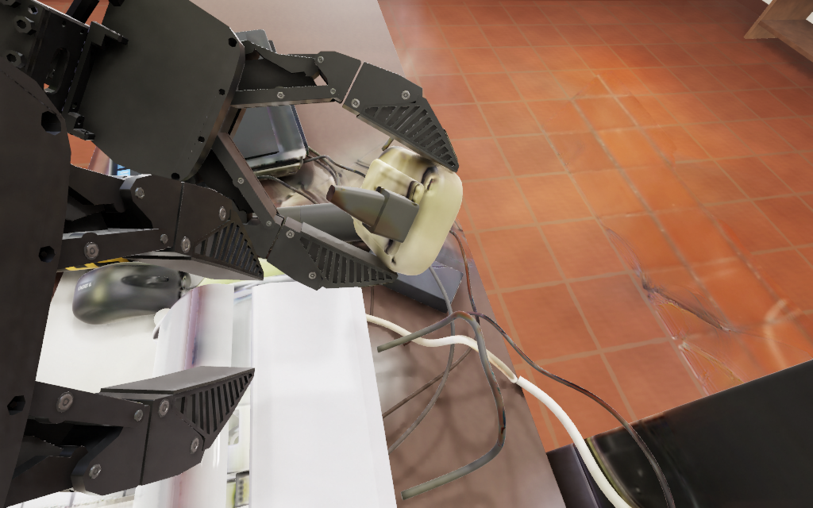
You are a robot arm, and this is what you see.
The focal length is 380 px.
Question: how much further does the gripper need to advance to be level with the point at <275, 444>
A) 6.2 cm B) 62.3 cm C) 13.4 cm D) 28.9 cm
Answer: A

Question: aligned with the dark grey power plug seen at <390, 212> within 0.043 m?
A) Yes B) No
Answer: B

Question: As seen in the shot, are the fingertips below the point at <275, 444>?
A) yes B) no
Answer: B

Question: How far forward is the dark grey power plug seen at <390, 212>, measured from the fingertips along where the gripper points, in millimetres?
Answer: 5 mm

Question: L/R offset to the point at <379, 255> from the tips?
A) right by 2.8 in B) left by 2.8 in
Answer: A

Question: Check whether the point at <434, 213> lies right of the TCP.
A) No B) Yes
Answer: B

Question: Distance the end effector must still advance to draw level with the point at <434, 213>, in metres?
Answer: 0.014 m

